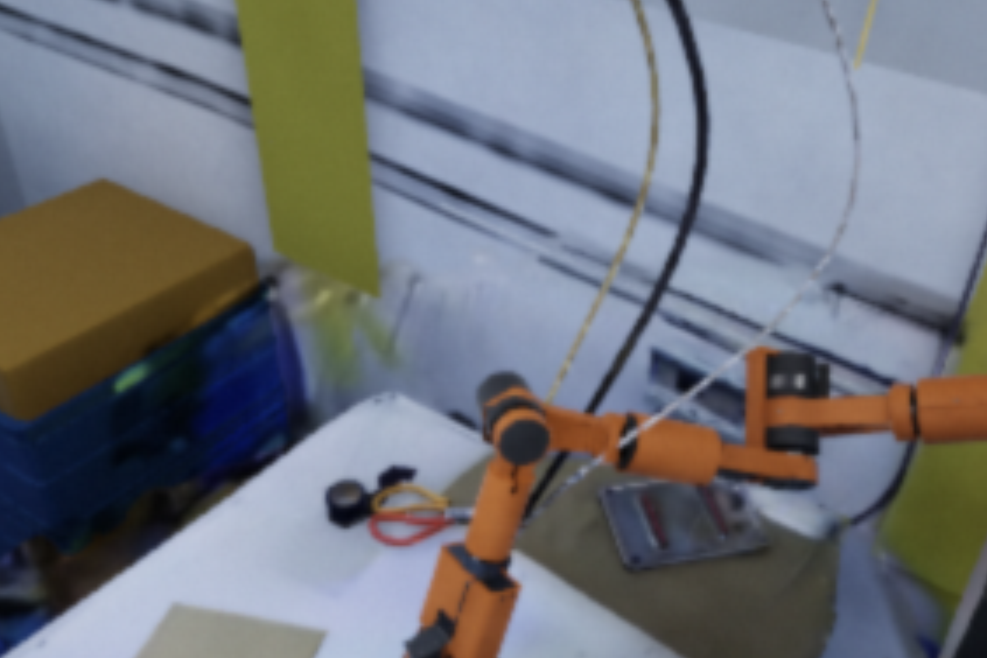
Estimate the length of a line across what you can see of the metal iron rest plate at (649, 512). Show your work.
Actual size ≈ 21.9 cm
Edge pixels: (609, 531), (755, 507)
Size in the image = sqrt((755 - 609)^2 + (531 - 507)^2) = 148 px
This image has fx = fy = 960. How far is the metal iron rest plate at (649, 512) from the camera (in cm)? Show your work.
Distance from the camera = focal length * actual size / size in the image = 960 * 21.9 / 148 = 142.1 cm
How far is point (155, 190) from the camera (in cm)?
217.5
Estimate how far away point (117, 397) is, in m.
1.848
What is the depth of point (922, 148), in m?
1.222
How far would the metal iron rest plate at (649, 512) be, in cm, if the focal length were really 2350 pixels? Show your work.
Distance from the camera = focal length * actual size / size in the image = 2350 * 21.9 / 148 = 347.7 cm
